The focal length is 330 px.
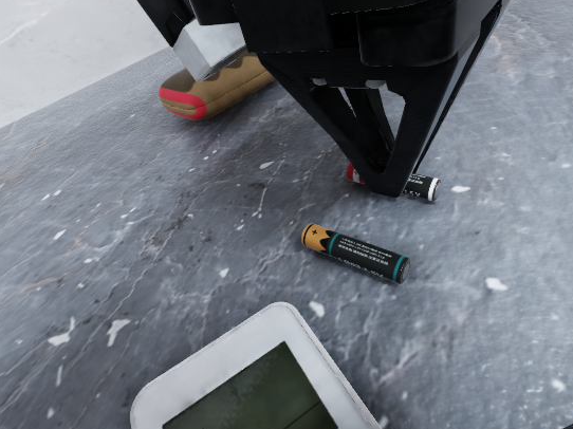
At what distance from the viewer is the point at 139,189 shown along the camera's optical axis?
0.211 metres

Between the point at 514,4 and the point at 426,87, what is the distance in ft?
1.038

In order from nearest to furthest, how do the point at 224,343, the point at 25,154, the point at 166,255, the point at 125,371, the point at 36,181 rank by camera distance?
the point at 224,343, the point at 125,371, the point at 166,255, the point at 36,181, the point at 25,154

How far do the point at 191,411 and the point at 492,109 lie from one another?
20.7 centimetres

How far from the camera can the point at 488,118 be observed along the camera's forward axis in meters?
0.181

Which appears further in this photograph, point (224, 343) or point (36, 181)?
point (36, 181)

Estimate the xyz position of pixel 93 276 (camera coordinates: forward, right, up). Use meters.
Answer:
(0.163, -0.091, -0.029)

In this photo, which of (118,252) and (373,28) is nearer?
(373,28)

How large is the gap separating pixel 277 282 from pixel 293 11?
96 millimetres

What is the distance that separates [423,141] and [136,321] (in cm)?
13.0

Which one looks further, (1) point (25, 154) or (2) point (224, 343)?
(1) point (25, 154)

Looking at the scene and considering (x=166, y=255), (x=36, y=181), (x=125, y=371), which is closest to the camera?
(x=125, y=371)

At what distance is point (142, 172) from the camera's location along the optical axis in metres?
0.226

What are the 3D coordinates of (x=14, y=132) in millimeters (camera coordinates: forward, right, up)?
(346, -274, 83)

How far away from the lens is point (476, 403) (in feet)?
0.292

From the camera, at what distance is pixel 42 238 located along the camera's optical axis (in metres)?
0.196

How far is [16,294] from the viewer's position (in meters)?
0.166

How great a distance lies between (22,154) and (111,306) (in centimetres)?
23.3

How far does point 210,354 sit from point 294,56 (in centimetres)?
9.6

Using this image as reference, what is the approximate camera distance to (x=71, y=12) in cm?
41.5

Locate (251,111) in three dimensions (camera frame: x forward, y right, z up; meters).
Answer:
(0.258, -0.027, 0.080)

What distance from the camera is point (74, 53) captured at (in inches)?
16.84

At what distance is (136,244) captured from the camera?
0.566 ft
